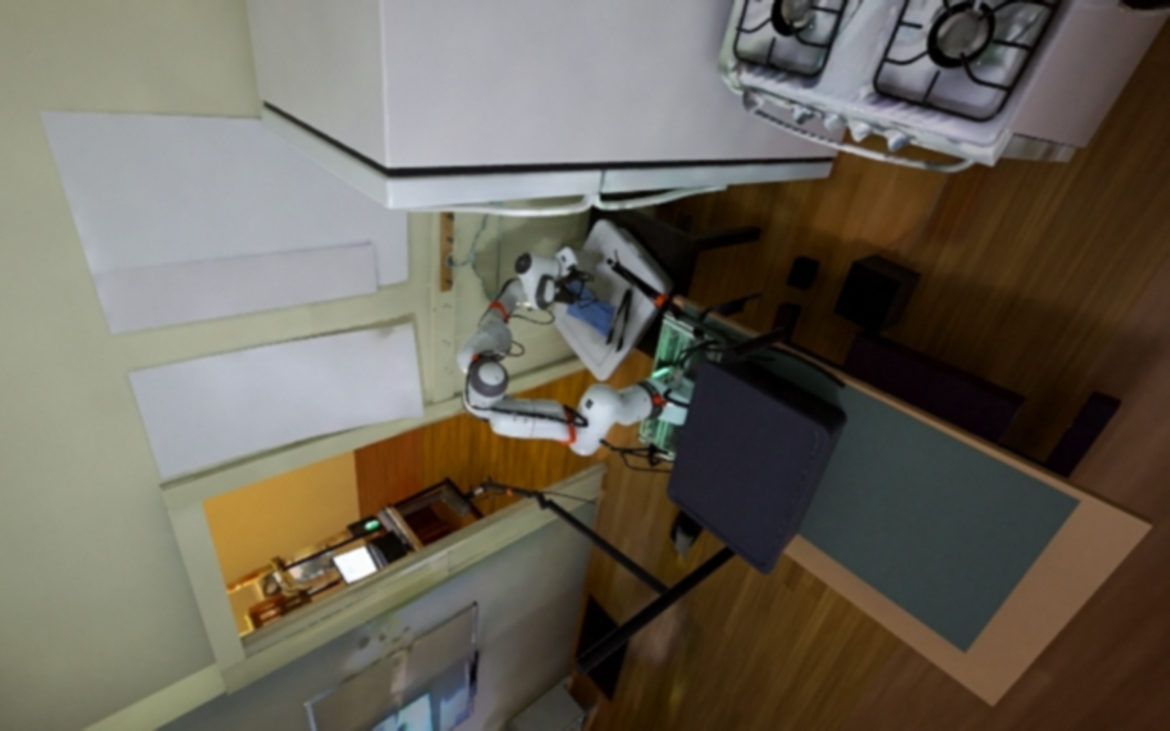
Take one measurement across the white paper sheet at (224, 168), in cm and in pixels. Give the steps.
Actual span ≈ 37.2 cm
Opposite edges: (221, 260), (226, 117)
Apparent span = √((226 - 221)² + (260 - 117)²) = 143 px
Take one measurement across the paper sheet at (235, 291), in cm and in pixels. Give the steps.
Actual span ≈ 16.2 cm
Opposite edges: (232, 258), (238, 313)
Apparent span = √((238 - 232)² + (313 - 258)²) = 55 px
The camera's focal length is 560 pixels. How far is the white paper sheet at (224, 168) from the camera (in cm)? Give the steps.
Depth = focal length · actual span / apparent span = 560 · 37.2 / 143 = 145.7 cm
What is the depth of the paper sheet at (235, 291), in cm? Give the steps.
Depth = focal length · actual span / apparent span = 560 · 16.2 / 55 = 164.9 cm
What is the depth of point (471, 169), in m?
1.077
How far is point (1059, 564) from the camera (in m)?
1.174
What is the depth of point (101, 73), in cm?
122.3
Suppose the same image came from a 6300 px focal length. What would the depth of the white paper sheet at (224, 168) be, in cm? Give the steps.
Depth = focal length · actual span / apparent span = 6300 · 37.2 / 143 = 1638.9 cm
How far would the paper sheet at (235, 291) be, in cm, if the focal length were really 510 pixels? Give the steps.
Depth = focal length · actual span / apparent span = 510 · 16.2 / 55 = 150.2 cm
